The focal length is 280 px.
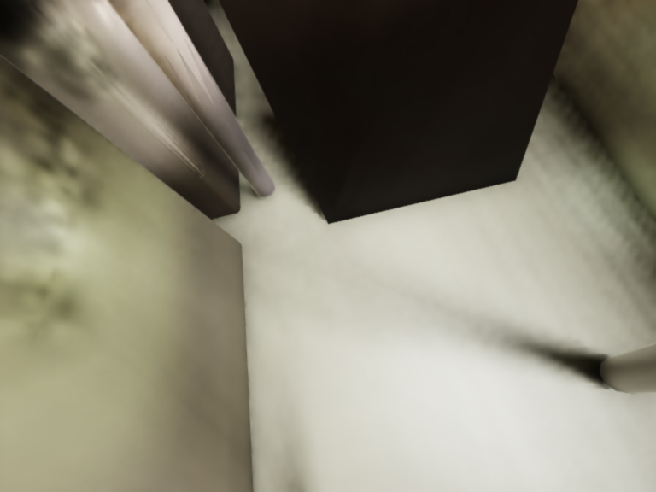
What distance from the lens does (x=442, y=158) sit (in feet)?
0.315

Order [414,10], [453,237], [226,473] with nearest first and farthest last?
[414,10], [226,473], [453,237]

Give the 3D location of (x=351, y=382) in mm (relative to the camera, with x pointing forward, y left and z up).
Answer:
(102, -8, -49)

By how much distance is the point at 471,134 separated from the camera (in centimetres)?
8.7

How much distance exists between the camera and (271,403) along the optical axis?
0.104 metres

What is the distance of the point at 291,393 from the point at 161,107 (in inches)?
4.19

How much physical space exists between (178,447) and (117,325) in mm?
33

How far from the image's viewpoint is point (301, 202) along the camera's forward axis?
133 millimetres

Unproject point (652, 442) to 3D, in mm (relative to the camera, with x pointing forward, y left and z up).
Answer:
(82, -93, -57)

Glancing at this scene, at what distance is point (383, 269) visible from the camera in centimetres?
11.5

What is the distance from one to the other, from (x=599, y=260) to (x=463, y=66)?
0.289 ft

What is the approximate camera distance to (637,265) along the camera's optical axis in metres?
0.099

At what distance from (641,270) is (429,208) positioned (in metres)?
0.073

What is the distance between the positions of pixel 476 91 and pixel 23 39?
0.339 feet

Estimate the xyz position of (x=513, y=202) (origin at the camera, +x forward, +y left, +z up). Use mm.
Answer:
(115, -75, 18)

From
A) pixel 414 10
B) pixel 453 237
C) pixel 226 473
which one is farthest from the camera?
pixel 453 237

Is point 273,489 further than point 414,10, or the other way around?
point 273,489

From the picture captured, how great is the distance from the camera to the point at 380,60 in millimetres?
61

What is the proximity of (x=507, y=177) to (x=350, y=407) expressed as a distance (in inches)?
4.19

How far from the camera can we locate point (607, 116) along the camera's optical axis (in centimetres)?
11.1

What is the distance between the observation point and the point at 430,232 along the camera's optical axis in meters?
0.116

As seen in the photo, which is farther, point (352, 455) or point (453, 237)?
point (453, 237)

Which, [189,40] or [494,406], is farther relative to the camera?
[494,406]
